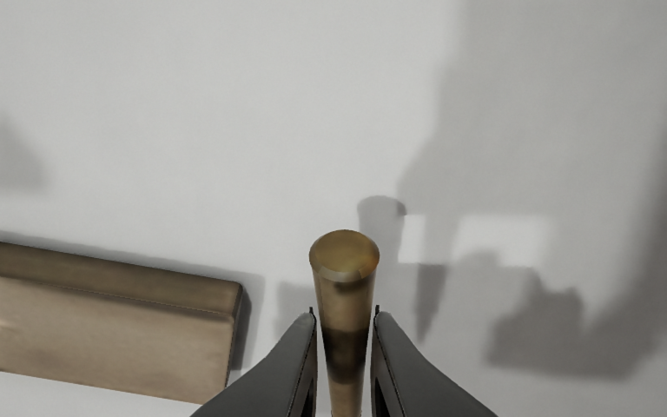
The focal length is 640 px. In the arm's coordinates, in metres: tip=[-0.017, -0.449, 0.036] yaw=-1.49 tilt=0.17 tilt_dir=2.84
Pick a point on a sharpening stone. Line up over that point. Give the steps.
Sharpening stone: at (138, 354)
Spot straight below the gripper: (351, 219)
Gap right in the picture ≈ -0.074 m
Gap up in the picture ≈ -0.052 m
Picture right, in the arm's axes = (cos(yaw), sin(yaw)) = (cos(-1.49), sin(-1.49)) = (0.081, -0.997)
Picture up, in the arm's axes = (-sin(yaw), cos(yaw)) = (0.997, 0.081)
Move = gap right * picture right + gap up * picture up = -0.074 * (0.081, -0.997) + (-0.052) * (0.997, 0.081) = (-0.058, 0.070) m
Target = tip + move = (-0.017, -0.449) + (-0.058, 0.070) = (-0.075, -0.379) m
Distance to move = sqrt((-0.058)^2 + 0.070^2) = 0.091 m
Lined up already (within 0.02 m)? 0.091 >= 0.02, so no
